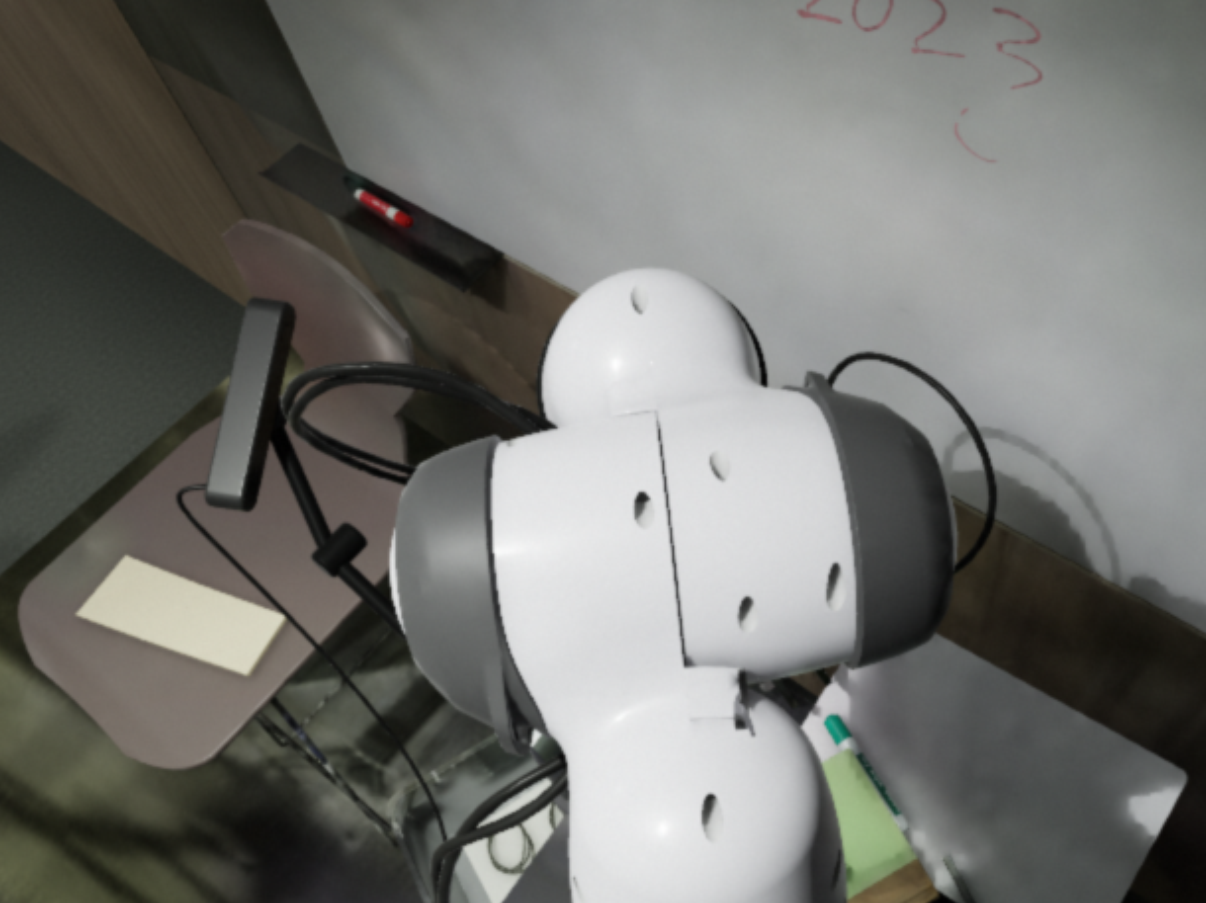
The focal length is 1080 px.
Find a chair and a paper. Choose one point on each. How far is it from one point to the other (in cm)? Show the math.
Chair: pixel (84, 658), depth ≈ 136.9 cm
Paper: pixel (155, 609), depth ≈ 138.4 cm
Gap in the image plane ≈ 10.3 cm
Depth gap = 138.4 - 136.9 = 1.5 cm
Total distance = √(gap in the image plane² + depth gap²) = √(10.3² + 1.5²) = 10.4 cm
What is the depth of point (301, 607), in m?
1.356
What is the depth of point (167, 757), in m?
1.271
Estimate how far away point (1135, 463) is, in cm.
93.4
